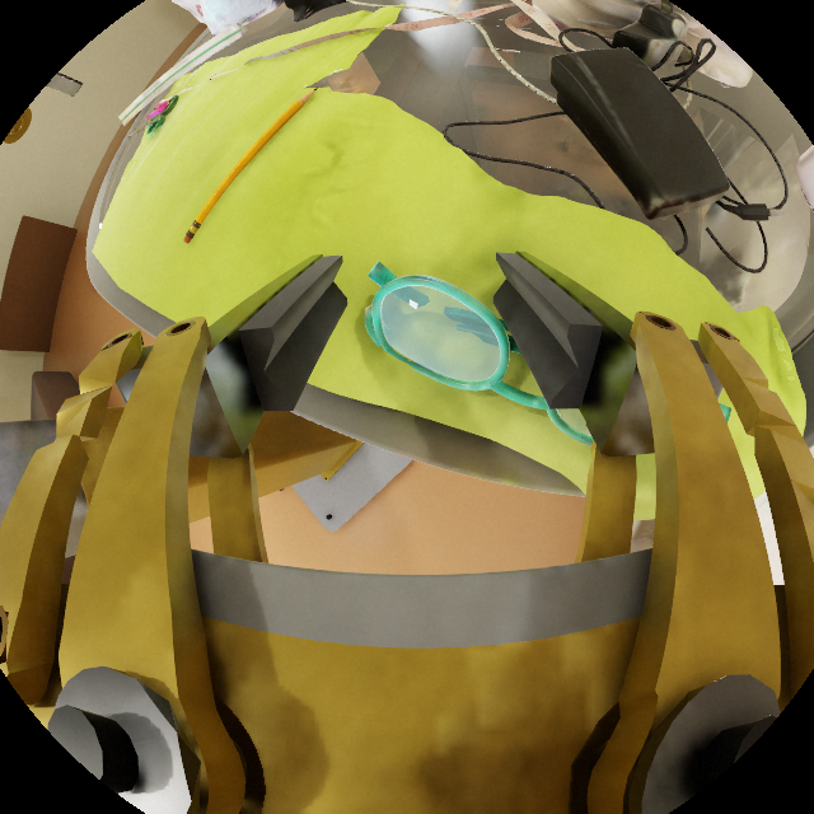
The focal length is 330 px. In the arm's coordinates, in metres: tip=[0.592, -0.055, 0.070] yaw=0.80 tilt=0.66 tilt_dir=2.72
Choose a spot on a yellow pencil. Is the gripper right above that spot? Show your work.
Yellow pencil: pixel (304, 99)
Going straight down, the gripper lands at: (423, 278)
Error right in the image: about -0.079 m
Error up in the image: about 0.157 m
Image right, in the arm's axes = (cos(yaw), sin(yaw)) = (cos(0.80), sin(0.80)) = (0.697, 0.717)
Image up, in the arm's axes = (-sin(yaw), cos(yaw)) = (-0.717, 0.697)
Move = error right * image right + error up * image up = -0.079 * (0.697, 0.717) + 0.157 * (-0.717, 0.697) = (-0.168, 0.053) m
Goal = tip + move = (0.592, -0.055) + (-0.168, 0.053) = (0.424, -0.002) m
Distance to move = sqrt((-0.168)^2 + 0.053^2) = 0.176 m
Lined up (within 0.02 m)? 0.176 >= 0.02, so no
